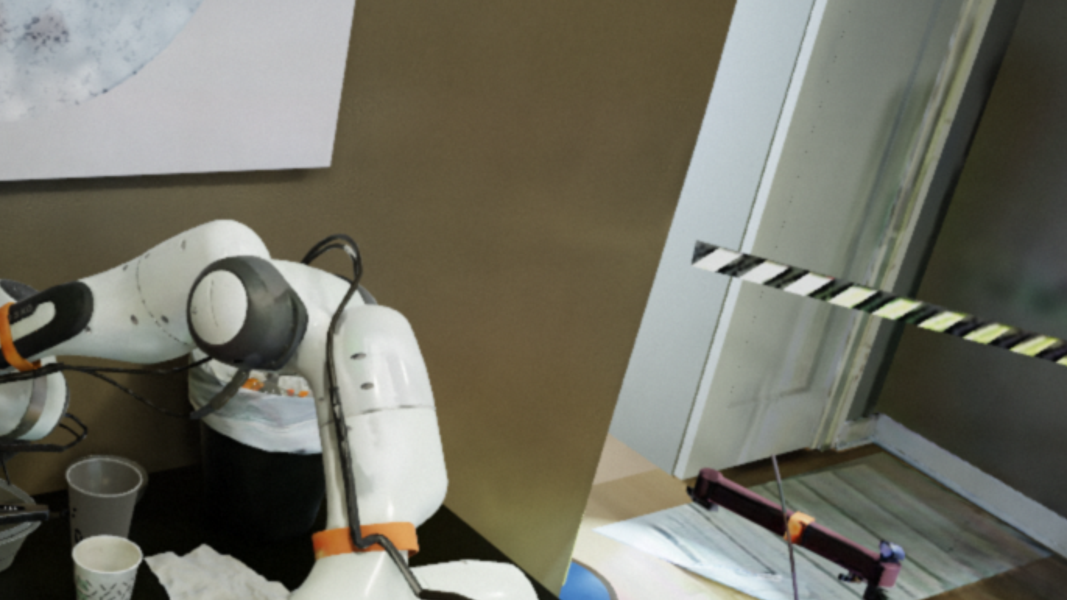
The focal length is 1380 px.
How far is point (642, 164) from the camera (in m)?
2.63
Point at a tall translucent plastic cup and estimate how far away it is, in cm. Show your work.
Position in the image: (108, 488)
Opposite edges: (70, 504), (135, 502)
Span in the image = √((135 - 70)² + (504 - 502)²) = 65 px
Actual span ≈ 8.4 cm
Distance from the camera = focal length · actual span / span in the image = 1380 · 8.4 / 65 = 178.3 cm
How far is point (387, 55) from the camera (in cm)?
213.2
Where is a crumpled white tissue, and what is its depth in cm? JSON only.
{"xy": [204, 585], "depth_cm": 197.0}
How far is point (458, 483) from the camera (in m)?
2.73
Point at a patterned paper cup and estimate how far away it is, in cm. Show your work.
Position in the image: (102, 592)
Opposite edges: (76, 586), (132, 586)
Span in the image = 132 - 76 = 56 px
Actual span ≈ 7.1 cm
Distance from the camera = focal length · actual span / span in the image = 1380 · 7.1 / 56 = 175.0 cm
